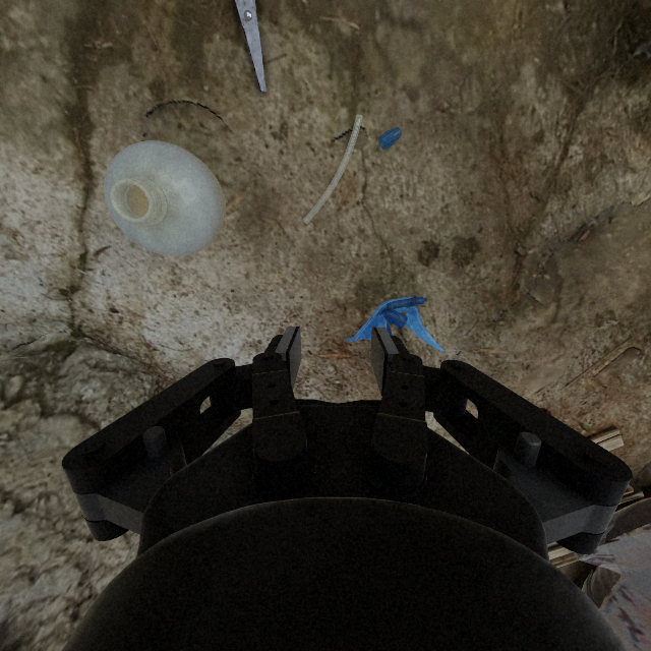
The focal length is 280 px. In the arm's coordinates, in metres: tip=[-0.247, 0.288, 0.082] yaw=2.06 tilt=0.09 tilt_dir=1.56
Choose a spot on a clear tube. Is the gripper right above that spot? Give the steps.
Clear tube: pixel (348, 150)
Going straight down, the gripper lands at: (324, 284)
Offset right in the picture ≈ 0.021 m
Offset up in the picture ≈ 0.117 m
Picture right, in the arm's axes = (cos(yaw), sin(yaw)) = (cos(2.06), sin(2.06)) = (-0.470, 0.883)
Picture up, in the arm's axes = (-sin(yaw), cos(yaw)) = (-0.883, -0.470)
Move = offset right * picture right + offset up * picture up = 0.021 * (-0.470, 0.883) + 0.117 * (-0.883, -0.470) = (-0.113, -0.036) m
Goal = tip + move = (-0.247, 0.288) + (-0.113, -0.036) = (-0.360, 0.252) m
Distance to move = sqrt((-0.113)^2 + (-0.036)^2) = 0.119 m
Lined up (within 0.02 m)? 0.119 >= 0.02, so no
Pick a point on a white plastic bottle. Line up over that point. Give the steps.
White plastic bottle: pixel (172, 200)
Going straight down, the gripper lands at: (324, 284)
Offset right in the picture ≈ -0.105 m
Offset up in the picture ≈ 0.077 m
Picture right, in the arm's axes = (cos(yaw), sin(yaw)) = (cos(2.06), sin(2.06)) = (-0.470, 0.883)
Picture up, in the arm's axes = (-sin(yaw), cos(yaw)) = (-0.883, -0.470)
Move = offset right * picture right + offset up * picture up = -0.105 * (-0.470, 0.883) + 0.077 * (-0.883, -0.470) = (-0.019, -0.129) m
Goal = tip + move = (-0.247, 0.288) + (-0.019, -0.129) = (-0.266, 0.159) m
Distance to move = sqrt((-0.019)^2 + (-0.129)^2) = 0.130 m
Lined up before moving (within 0.02 m)? 0.130 >= 0.02, so no
